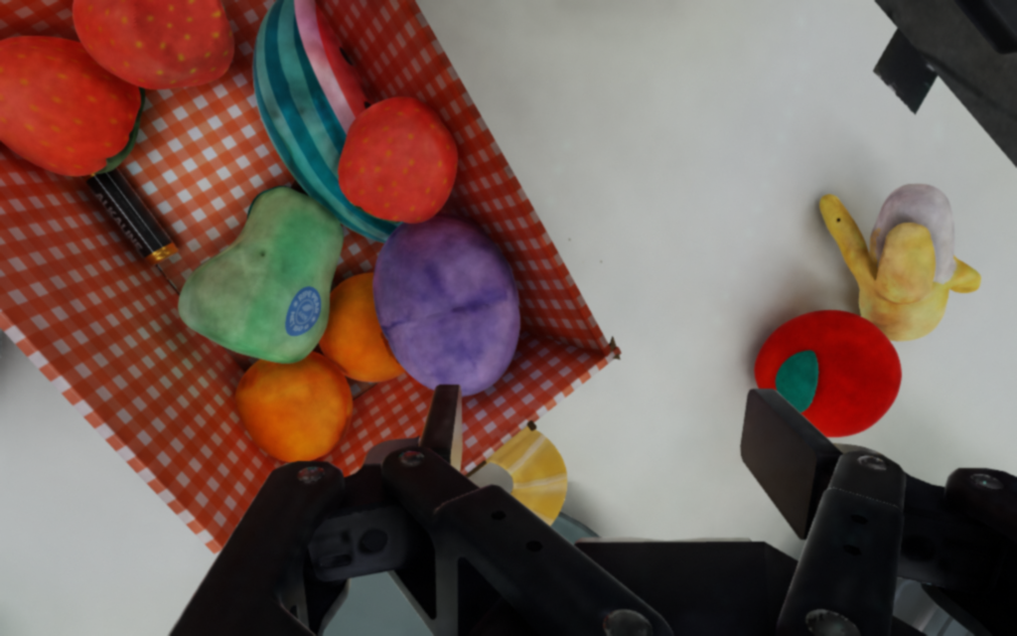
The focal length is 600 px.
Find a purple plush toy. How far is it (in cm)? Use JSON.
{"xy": [419, 287], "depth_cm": 25.1}
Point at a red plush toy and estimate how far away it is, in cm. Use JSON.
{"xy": [406, 142], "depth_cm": 23.2}
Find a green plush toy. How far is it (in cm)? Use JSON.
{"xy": [285, 259], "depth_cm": 26.2}
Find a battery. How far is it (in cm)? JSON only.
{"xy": [110, 196], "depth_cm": 26.6}
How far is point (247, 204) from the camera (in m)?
0.296
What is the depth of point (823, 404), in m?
0.356
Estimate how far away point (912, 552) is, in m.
0.115
